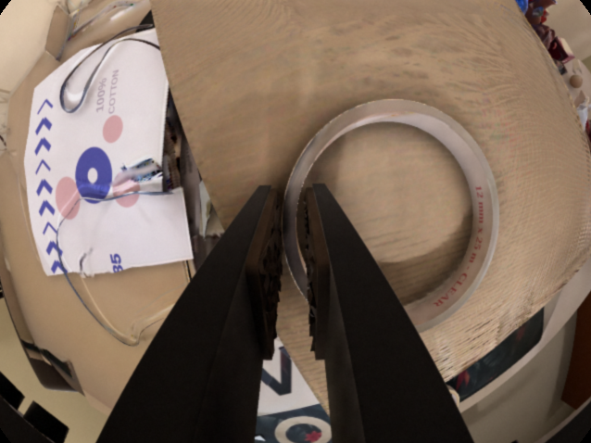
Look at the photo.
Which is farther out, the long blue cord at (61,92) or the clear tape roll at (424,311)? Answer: The long blue cord.
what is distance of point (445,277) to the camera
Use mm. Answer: 93 millimetres.
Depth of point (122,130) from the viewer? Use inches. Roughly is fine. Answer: 7 inches.
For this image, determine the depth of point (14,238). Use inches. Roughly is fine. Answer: 8 inches.
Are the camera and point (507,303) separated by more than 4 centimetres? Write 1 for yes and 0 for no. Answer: 1
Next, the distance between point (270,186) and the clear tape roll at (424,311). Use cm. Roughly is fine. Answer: 8 centimetres.
